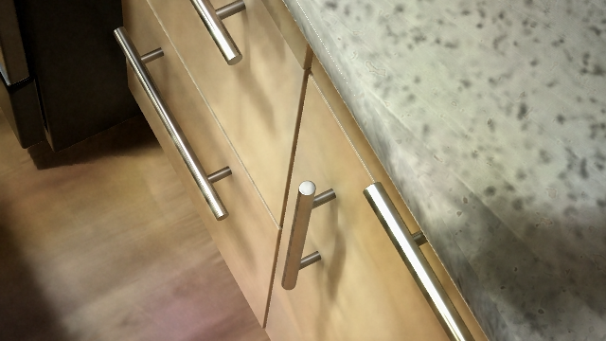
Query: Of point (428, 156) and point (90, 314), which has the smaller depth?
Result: point (428, 156)
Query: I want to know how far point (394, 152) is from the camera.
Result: 0.82 metres
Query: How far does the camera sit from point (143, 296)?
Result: 1.68 metres
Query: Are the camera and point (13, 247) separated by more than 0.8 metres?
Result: yes
